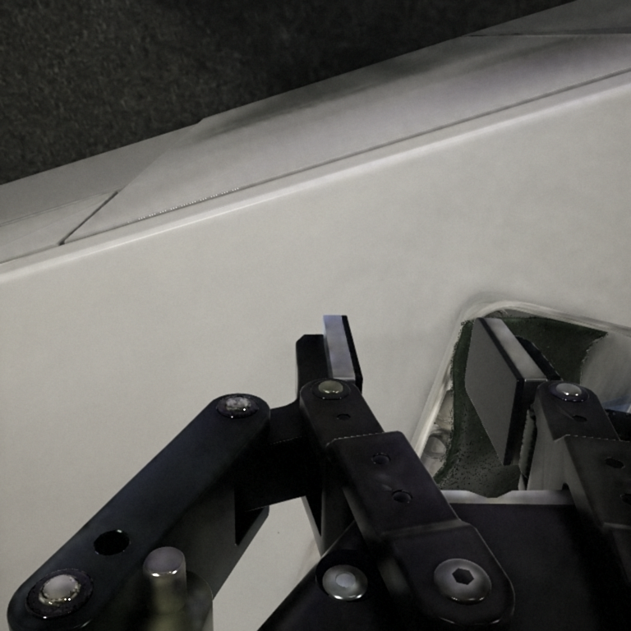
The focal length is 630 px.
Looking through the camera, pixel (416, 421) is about 41.4 cm away.
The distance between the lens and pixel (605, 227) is 36.5 cm.
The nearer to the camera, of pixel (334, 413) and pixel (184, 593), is pixel (184, 593).
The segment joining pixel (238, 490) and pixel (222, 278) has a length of 26.1 cm.
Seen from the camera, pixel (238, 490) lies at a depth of 11.8 cm.
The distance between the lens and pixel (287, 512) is 44.0 cm.
